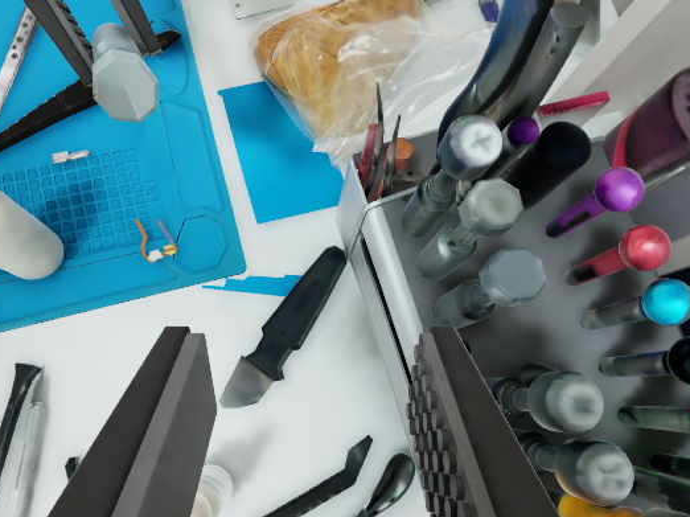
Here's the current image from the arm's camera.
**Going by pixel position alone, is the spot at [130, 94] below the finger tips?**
no

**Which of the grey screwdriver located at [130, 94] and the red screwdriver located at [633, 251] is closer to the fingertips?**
the grey screwdriver

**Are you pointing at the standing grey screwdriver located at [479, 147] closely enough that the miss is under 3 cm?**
no

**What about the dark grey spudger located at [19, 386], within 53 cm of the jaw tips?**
yes

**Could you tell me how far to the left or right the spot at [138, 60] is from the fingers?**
4.8 cm to the left

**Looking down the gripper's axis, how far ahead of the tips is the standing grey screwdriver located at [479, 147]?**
7.5 cm

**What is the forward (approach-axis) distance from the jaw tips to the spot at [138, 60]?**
7.5 cm

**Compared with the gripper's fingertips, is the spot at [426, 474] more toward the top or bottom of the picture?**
bottom

